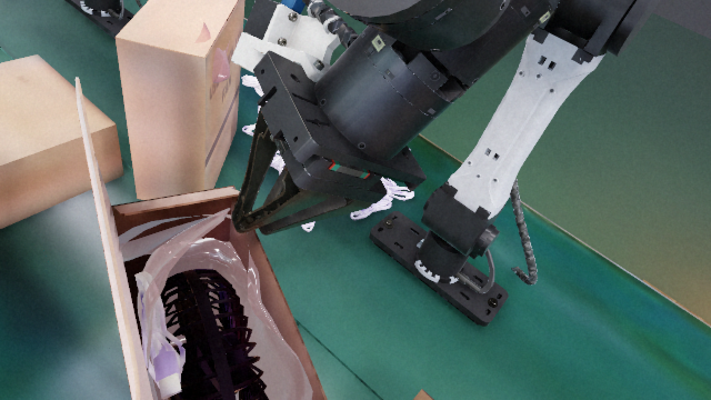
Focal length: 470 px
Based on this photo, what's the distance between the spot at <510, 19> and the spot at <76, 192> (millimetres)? roughly 600 mm
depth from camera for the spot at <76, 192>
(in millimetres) roughly 614 mm
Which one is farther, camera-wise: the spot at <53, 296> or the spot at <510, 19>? the spot at <53, 296>
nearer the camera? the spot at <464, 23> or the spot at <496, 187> the spot at <464, 23>
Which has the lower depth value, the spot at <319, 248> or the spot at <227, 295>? the spot at <227, 295>
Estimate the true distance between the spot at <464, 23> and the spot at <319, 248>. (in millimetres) roughly 505 mm
